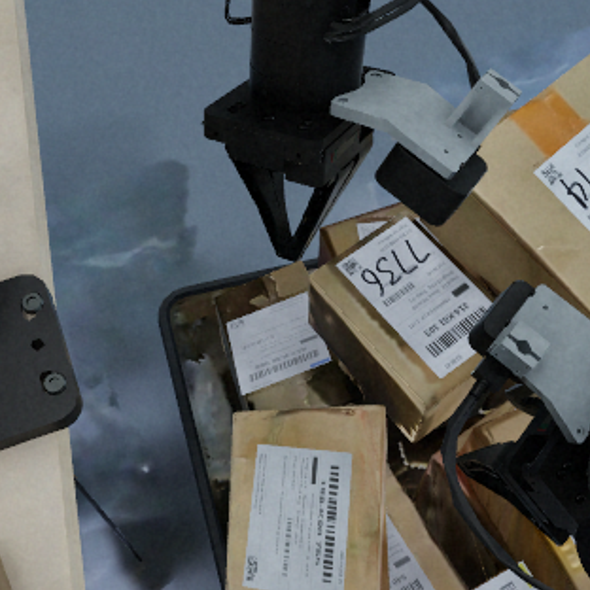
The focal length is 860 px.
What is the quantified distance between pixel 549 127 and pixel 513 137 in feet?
0.10

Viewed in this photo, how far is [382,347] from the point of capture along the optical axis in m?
0.67

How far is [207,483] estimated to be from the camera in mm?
891

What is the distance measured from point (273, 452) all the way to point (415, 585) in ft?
0.75

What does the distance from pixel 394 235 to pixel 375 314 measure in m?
0.07

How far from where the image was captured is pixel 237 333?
33.23 inches

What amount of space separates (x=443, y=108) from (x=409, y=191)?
5.0 cm

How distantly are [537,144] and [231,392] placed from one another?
1.436 feet

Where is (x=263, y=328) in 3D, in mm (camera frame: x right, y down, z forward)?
(-31, 33, 847)

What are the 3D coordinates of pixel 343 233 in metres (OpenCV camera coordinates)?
(0.044, -0.057, 0.822)

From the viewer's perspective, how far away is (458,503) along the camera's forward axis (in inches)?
16.79

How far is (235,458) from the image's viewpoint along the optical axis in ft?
1.96

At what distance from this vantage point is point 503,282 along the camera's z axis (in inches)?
26.55

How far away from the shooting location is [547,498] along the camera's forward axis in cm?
46.7

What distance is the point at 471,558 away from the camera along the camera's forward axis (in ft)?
2.45

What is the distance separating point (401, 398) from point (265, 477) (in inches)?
5.76

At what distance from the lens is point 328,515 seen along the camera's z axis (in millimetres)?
573

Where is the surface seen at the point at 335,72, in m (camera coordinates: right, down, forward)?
(0.019, -0.106, 0.421)
